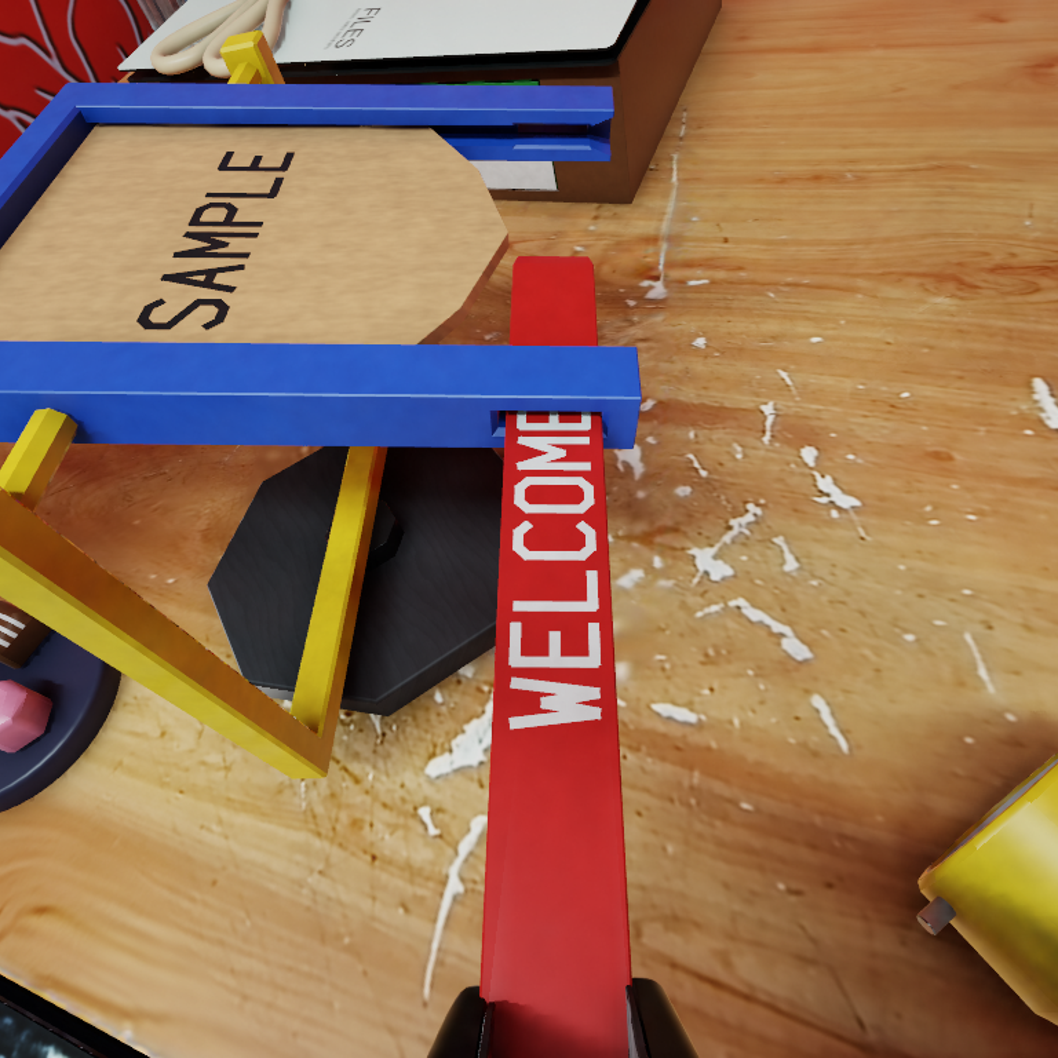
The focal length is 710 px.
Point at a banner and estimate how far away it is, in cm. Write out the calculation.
Pixel: (551, 621)
Edge pixels: (492, 734), (618, 734)
Size in the image = 618 - 492 = 126 px
Actual size ≈ 1.8 cm
Distance from the camera = focal length × actual size / size in the image = 710 × 1.8 / 126 = 10.1 cm
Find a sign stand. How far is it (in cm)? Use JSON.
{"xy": [309, 608], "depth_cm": 26.2}
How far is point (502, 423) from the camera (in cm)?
13.7
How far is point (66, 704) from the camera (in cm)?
26.3
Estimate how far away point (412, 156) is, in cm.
18.7
